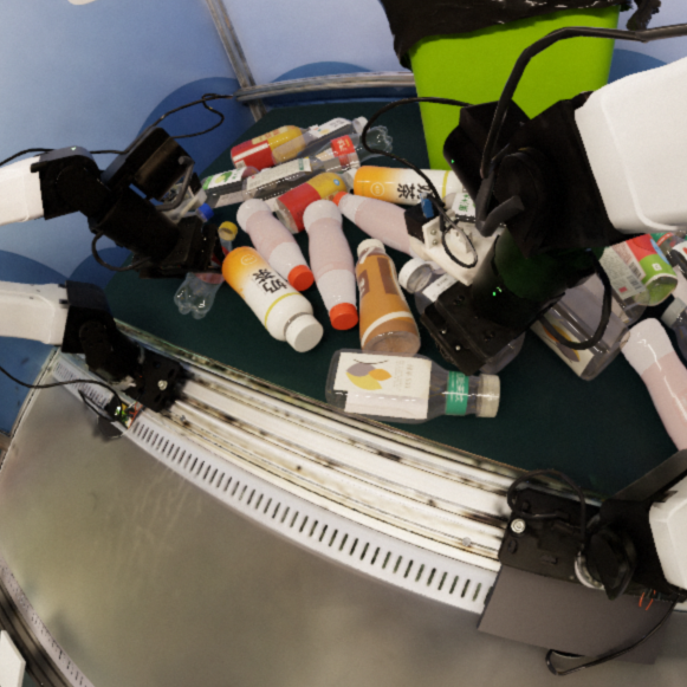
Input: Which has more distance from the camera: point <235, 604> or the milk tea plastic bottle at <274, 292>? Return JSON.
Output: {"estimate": "milk tea plastic bottle at <274, 292>"}
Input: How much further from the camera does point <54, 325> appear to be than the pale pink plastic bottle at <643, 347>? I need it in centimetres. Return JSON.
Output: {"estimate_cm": 5.3}
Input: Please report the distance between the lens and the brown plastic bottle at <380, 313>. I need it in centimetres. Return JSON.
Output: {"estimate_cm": 37.0}
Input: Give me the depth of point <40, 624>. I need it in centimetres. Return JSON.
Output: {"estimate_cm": 32.4}
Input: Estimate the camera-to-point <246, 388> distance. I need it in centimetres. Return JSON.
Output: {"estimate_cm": 43.9}
